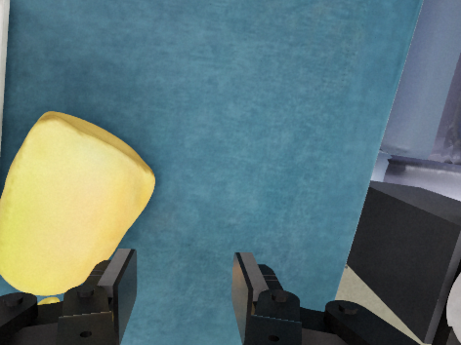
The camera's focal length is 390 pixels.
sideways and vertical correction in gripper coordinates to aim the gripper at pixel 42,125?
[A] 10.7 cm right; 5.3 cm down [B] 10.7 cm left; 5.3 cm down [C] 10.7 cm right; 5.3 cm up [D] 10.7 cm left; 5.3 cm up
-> D
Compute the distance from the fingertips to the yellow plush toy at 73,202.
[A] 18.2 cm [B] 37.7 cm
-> A
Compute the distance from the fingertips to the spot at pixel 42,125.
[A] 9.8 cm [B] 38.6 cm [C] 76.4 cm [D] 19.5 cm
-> D
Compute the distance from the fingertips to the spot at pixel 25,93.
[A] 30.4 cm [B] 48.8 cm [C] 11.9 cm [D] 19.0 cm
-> A
